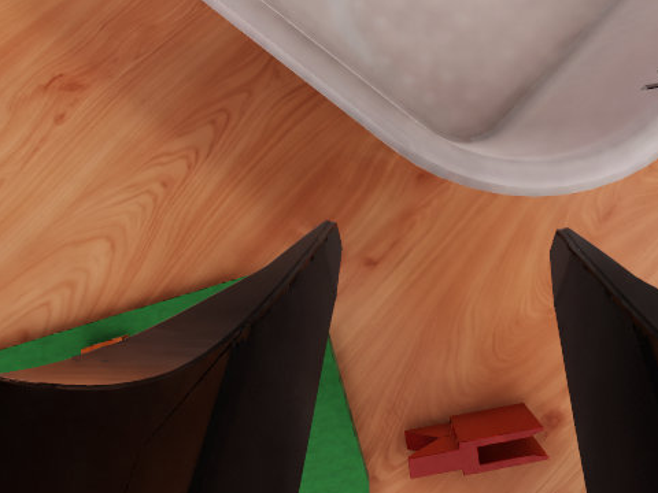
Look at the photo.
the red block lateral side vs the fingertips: right
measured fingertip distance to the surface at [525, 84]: 9.8 inches
